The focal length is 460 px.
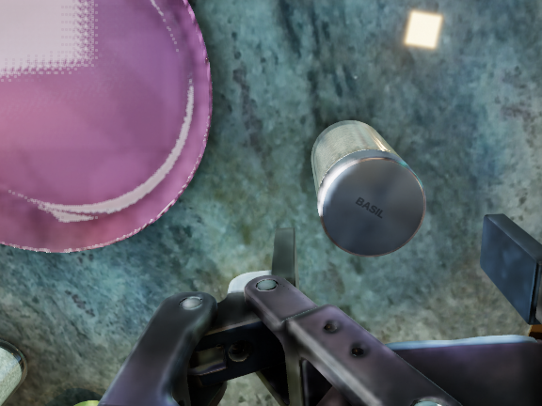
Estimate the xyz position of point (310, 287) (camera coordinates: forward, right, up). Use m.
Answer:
(0.303, 0.027, -0.055)

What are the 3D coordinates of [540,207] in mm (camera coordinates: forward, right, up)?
(276, 168, -3)

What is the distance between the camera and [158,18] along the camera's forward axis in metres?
0.249

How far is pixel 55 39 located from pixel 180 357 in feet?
0.727

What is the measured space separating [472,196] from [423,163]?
0.126 feet

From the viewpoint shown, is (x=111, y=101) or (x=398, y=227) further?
(x=111, y=101)

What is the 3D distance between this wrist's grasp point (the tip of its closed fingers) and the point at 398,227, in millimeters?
23

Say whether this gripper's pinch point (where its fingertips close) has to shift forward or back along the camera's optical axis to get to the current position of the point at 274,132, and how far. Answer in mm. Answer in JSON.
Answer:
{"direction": "forward", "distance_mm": 100}

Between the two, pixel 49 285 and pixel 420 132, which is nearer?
pixel 420 132

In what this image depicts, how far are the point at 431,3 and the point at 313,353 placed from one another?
21.9cm

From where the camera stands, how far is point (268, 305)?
108mm

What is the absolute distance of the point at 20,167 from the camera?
0.281 metres

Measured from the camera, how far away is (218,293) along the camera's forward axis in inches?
12.11

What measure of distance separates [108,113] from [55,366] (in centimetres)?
18.6

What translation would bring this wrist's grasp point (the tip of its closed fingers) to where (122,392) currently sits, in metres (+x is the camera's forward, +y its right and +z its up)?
(-0.082, -0.069, -0.021)

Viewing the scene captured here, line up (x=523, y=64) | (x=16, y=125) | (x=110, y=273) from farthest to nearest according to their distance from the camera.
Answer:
(x=110, y=273) > (x=16, y=125) > (x=523, y=64)

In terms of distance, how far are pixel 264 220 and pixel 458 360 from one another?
0.205 meters

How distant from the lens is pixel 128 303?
313mm

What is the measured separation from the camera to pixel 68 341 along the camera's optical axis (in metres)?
0.326

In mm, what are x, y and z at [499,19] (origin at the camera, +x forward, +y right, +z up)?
(241, 123, 99)

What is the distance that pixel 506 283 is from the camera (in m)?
0.141

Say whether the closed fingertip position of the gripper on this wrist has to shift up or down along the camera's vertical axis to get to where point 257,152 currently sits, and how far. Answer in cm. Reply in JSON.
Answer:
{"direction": "up", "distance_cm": 4.3}

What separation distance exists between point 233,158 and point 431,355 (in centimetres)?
20.1

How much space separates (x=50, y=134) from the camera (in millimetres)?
273

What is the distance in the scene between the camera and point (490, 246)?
152 millimetres

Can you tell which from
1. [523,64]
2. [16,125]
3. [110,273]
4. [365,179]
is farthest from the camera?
[110,273]

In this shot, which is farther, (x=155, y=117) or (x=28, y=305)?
(x=28, y=305)
